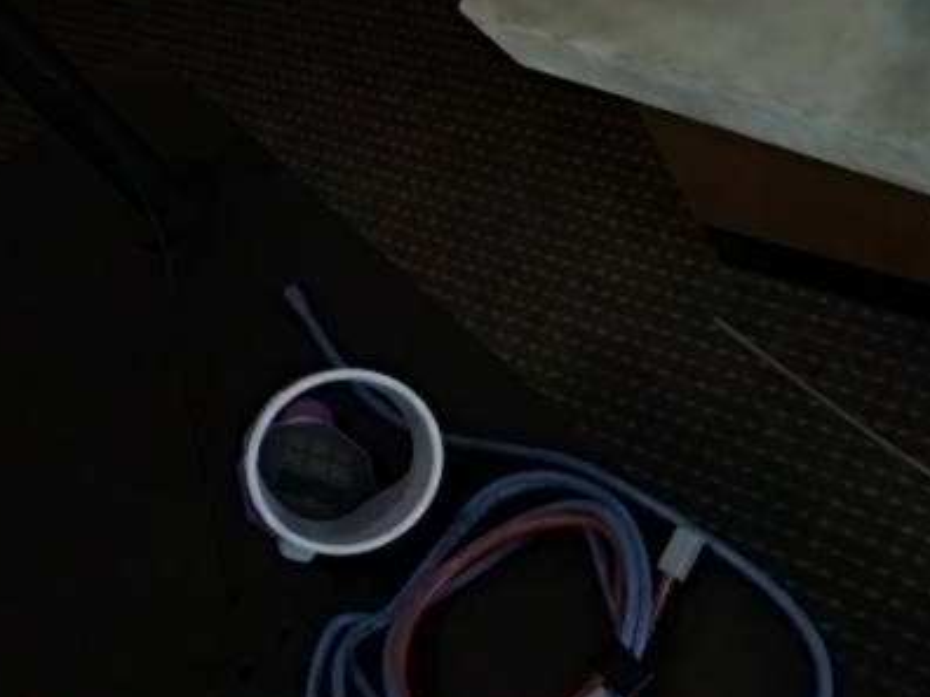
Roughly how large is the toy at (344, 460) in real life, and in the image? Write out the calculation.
True size ≈ 10.3 cm
Opposite edges: (239, 482), (441, 441)
Apparent size = √((441 − 239)² + (482 − 441)²) = 206 px
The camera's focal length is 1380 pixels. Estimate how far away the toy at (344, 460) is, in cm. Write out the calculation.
Distance from the camera = focal length × true size ÷ apparent size = 1380 × 10.3 ÷ 206 = 69.0 cm
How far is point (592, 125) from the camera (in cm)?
176.8
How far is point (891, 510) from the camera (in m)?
1.321
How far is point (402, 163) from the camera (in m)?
1.887
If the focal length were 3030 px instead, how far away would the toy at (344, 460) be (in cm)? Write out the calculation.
Distance from the camera = focal length × true size ÷ apparent size = 3030 × 10.3 ÷ 206 = 151.5 cm
